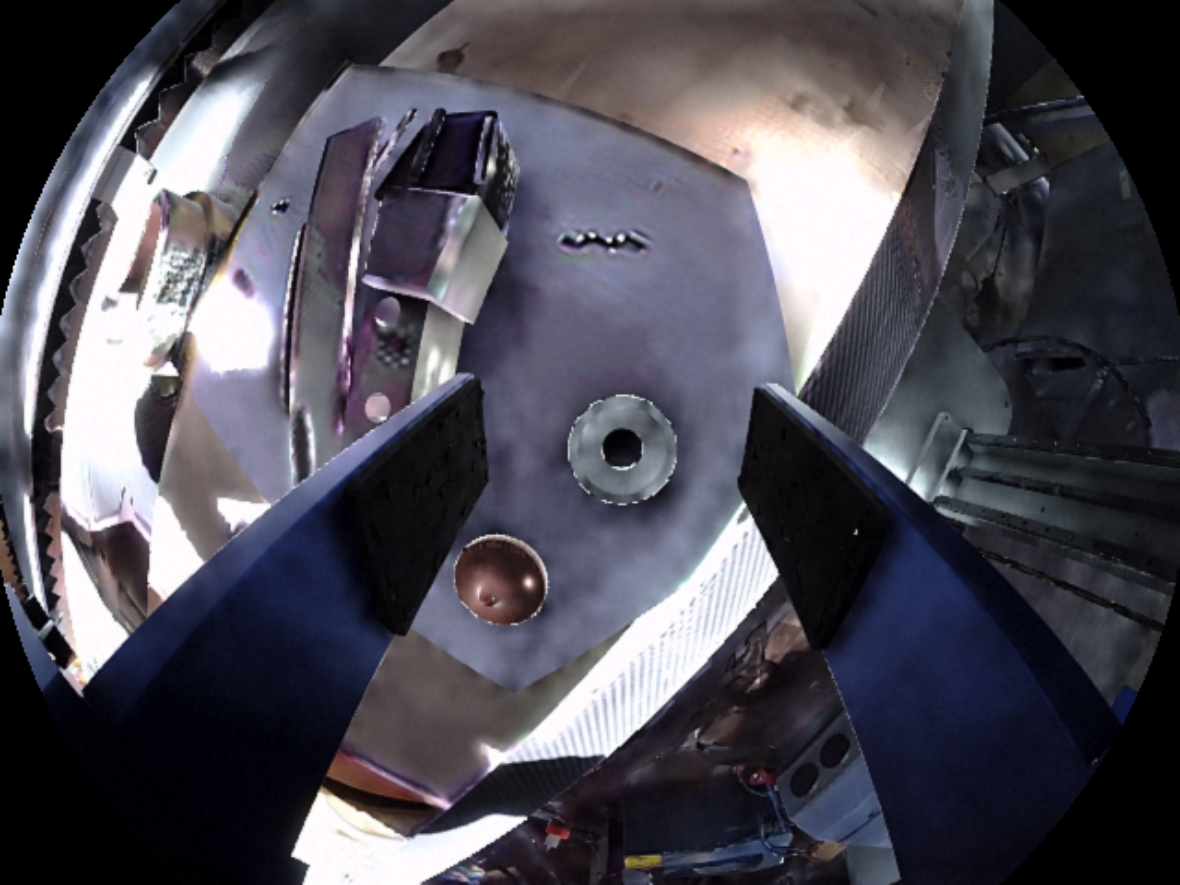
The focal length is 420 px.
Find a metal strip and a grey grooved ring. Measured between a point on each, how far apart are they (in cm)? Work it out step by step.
Metal strip: at (318, 270), depth: about 10.5 cm
Grey grooved ring: at (644, 421), depth: about 9.5 cm
Difference across the image: about 11.1 cm
Depth difference = 10.5 - 9.5 = 1.0 cm
Total distance = sqrt(difference across the image^2 + depth difference^2) = sqrt(11.1^2 + 1.0^2) = 11.1 cm
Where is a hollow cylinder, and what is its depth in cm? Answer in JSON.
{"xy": [148, 336], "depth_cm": 9.8}
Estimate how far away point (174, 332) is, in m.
0.11
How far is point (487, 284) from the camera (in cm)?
10.3
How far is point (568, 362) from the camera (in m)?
0.11
